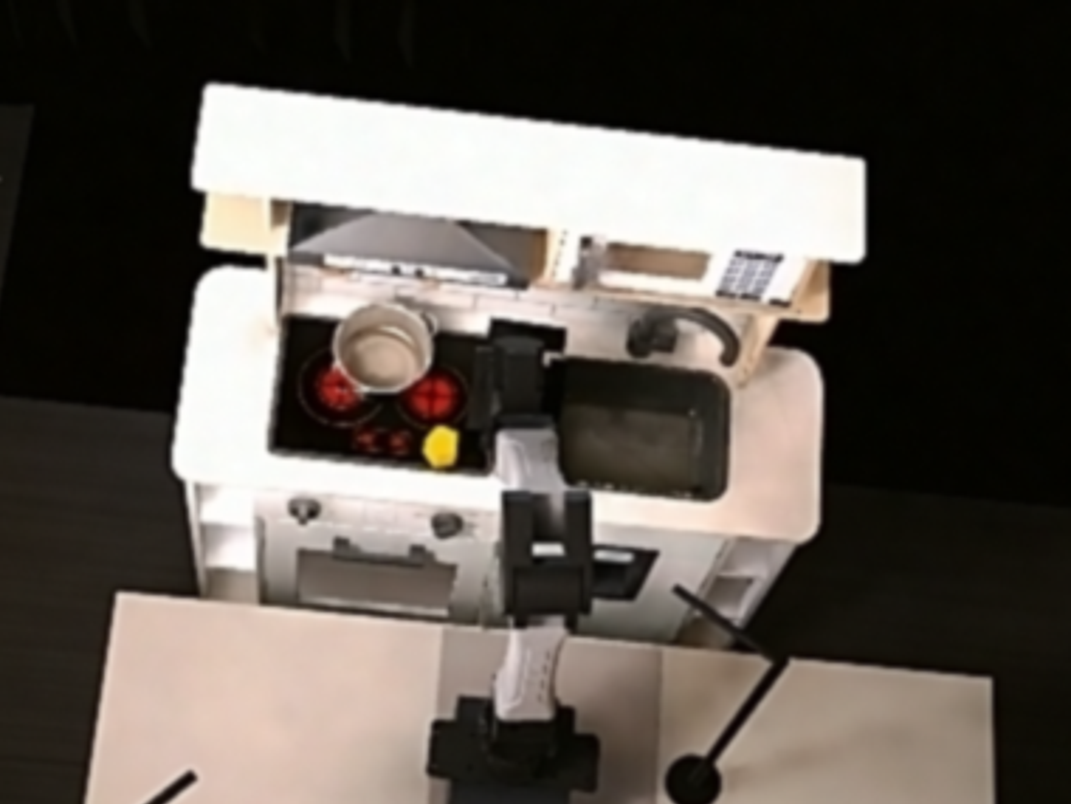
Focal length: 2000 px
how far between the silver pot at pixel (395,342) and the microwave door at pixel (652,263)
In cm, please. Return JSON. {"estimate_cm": 42}
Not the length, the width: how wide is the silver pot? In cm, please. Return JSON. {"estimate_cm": 12}
